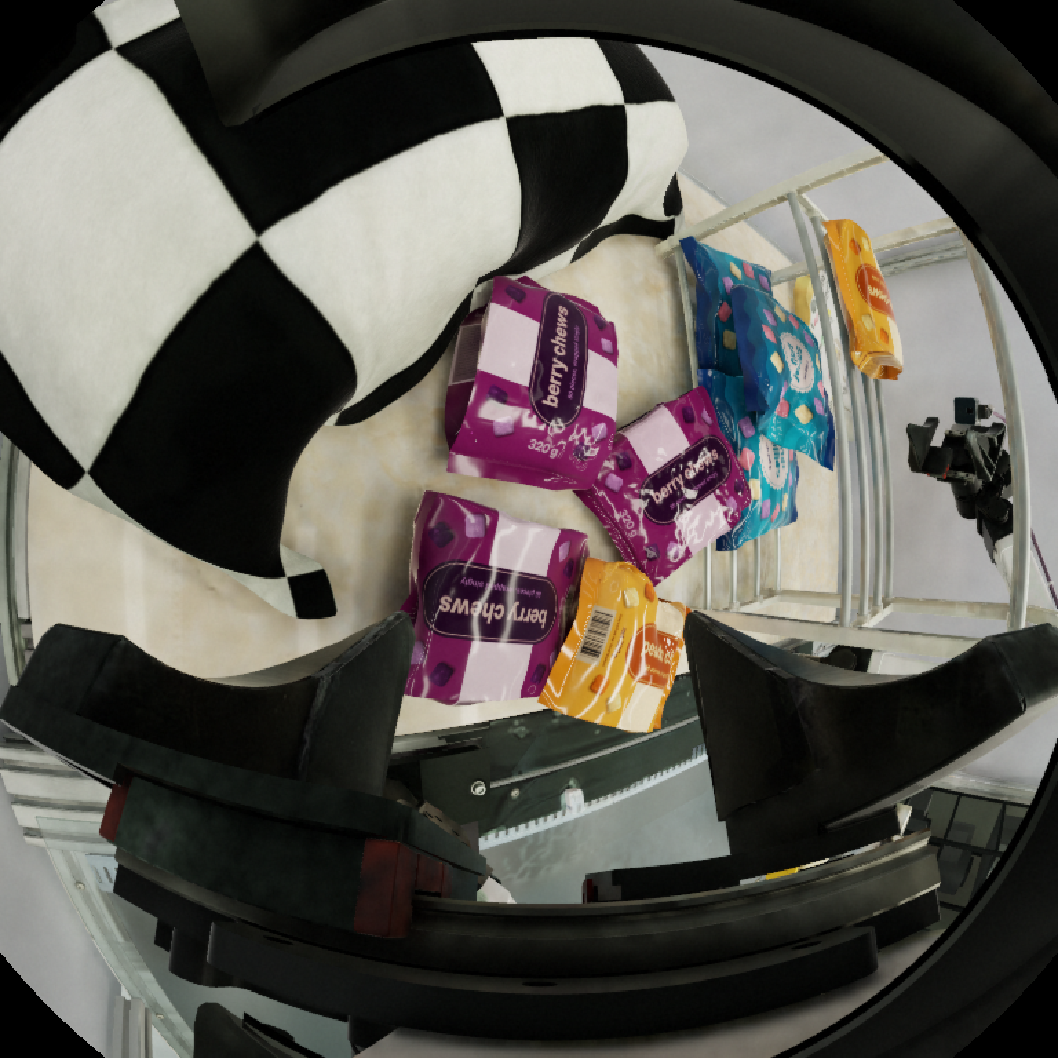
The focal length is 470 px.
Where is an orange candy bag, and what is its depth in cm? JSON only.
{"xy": [595, 681], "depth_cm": 34.5}
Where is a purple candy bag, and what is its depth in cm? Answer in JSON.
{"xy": [500, 389], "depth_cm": 30.9}
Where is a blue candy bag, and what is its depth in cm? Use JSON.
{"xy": [758, 317], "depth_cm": 41.8}
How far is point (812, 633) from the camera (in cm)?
36.6
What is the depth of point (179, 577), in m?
0.246
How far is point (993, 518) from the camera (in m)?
0.414
